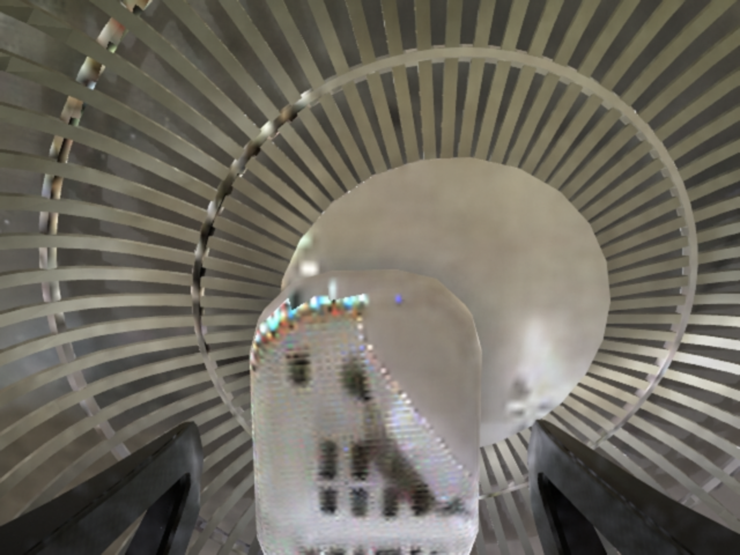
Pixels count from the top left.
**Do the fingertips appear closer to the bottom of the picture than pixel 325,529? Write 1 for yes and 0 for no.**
0

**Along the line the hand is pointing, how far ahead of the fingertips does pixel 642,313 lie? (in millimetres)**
15 millimetres

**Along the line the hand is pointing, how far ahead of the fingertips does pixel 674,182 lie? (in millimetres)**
14 millimetres

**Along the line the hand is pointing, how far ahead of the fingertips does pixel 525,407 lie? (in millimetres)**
14 millimetres

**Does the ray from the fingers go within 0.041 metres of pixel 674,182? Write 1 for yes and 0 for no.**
0

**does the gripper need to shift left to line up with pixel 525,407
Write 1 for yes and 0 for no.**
0

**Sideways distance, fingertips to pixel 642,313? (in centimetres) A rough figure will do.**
right 8 centimetres

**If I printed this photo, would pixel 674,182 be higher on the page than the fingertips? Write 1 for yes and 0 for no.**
1

